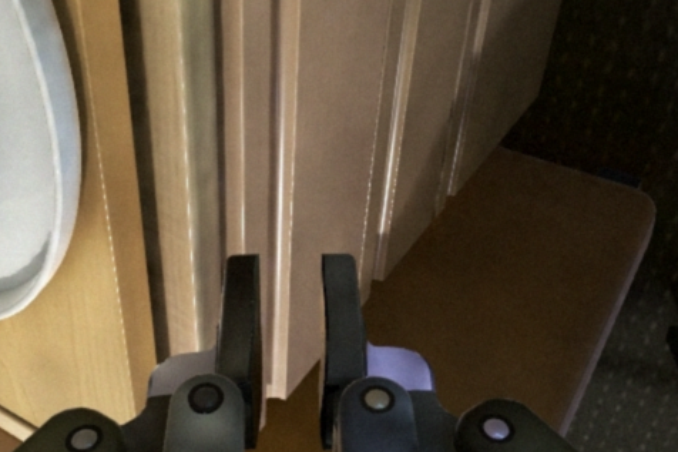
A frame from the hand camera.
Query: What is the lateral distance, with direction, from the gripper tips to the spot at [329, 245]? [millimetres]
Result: 24 millimetres right
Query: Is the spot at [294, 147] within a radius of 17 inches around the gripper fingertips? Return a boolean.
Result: true
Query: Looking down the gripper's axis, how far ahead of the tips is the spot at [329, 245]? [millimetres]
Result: 217 millimetres
